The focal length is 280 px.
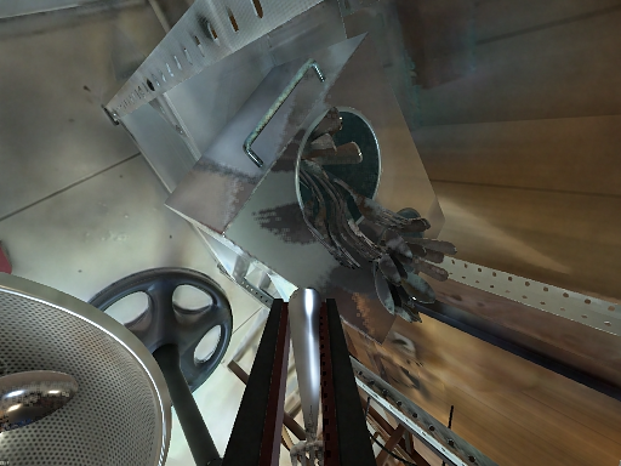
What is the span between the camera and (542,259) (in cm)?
45.1

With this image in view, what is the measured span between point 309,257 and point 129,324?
68.1cm

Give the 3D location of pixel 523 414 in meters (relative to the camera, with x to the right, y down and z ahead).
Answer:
(0.583, 0.496, 0.760)

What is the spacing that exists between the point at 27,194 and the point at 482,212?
850 mm

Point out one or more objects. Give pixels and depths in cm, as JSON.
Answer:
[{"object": "fan", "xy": [172, 336], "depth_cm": 73.4}, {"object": "utensils", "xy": [365, 253], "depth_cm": 27.3}, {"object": "metal utensil", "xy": [38, 387], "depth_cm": 19.2}]

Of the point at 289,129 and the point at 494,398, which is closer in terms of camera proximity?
the point at 289,129

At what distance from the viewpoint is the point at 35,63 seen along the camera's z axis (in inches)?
20.14

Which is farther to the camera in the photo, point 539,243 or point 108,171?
point 108,171

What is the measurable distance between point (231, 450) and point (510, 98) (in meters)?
0.452

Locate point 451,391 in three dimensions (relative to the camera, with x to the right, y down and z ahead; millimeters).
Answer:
(498, 558, 980)

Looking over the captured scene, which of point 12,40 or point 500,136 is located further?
point 12,40

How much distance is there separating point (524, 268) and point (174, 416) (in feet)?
3.325

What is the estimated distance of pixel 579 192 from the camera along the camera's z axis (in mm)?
362

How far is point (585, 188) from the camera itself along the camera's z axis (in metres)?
0.355

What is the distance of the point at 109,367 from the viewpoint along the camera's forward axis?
0.201 m

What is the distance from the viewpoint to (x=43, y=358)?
7.82 inches

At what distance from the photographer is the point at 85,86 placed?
562 millimetres

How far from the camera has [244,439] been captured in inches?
2.89
